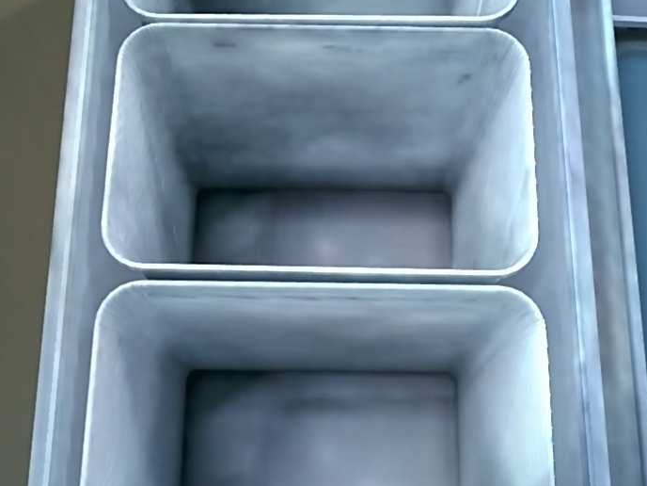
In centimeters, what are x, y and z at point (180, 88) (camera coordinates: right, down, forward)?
(-3.6, -3.9, 20.9)

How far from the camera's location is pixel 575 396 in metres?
0.159

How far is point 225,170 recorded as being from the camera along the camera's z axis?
257 mm

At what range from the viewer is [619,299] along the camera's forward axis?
16.4cm

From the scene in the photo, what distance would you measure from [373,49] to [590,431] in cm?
9.5

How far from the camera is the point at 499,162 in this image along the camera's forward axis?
0.202 metres

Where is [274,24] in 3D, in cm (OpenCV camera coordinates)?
(-1.1, -4.9, 18.7)

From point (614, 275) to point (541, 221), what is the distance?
2.3 cm

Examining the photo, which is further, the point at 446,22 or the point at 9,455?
the point at 9,455

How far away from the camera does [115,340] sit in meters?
0.176

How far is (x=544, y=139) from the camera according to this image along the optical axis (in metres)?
0.181

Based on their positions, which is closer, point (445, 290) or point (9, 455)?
point (445, 290)

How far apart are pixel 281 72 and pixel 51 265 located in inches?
2.87

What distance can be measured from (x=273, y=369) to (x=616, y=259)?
11.9 cm

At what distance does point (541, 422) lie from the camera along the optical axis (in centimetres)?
16.3

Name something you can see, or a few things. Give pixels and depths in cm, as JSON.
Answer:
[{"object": "rectangular container", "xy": [458, 429], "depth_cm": 24.7}]

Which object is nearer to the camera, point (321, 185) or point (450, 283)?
point (450, 283)

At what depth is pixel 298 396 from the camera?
9.96 inches
